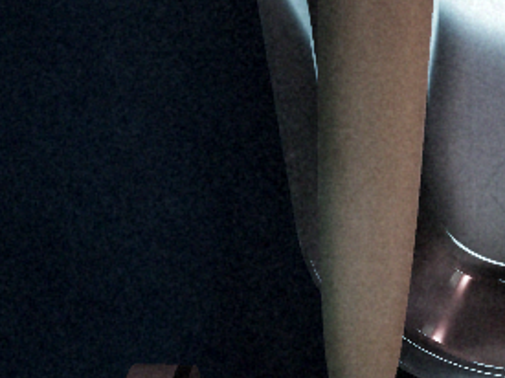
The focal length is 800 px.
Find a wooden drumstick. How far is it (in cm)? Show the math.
Location: (384, 169)
Edges: (318, 227), (416, 227)
Size in the image = 416 - 318 = 98 px
True size ≈ 1.6 cm
Distance = focal length × true size / size in the image = 800 × 1.6 / 98 = 13.1 cm
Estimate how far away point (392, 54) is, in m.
0.110
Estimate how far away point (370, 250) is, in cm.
12.7
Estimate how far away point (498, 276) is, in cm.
16.1
